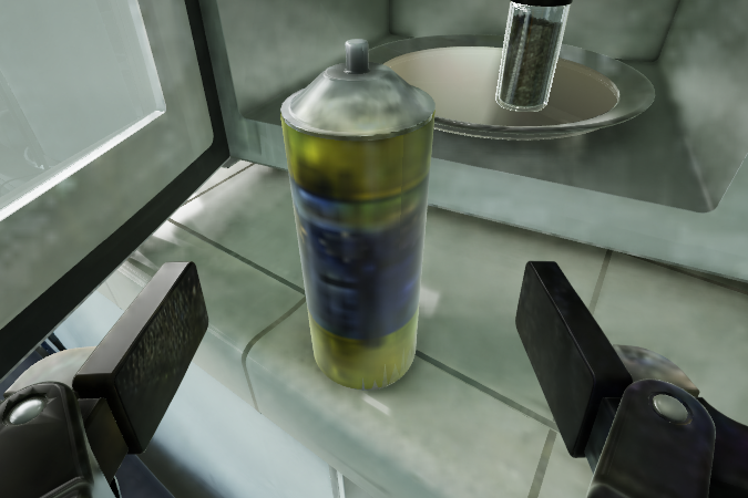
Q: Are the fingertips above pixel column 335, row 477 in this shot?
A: Yes
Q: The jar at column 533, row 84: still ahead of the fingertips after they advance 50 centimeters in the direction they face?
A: No
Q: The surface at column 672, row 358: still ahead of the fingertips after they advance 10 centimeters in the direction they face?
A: No
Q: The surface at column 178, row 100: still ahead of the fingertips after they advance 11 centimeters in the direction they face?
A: Yes
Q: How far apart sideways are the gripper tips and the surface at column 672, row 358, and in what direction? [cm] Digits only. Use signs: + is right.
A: 16.7
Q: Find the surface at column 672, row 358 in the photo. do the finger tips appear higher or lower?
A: Higher
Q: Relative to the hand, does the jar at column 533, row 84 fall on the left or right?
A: right
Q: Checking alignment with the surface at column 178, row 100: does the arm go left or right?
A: left
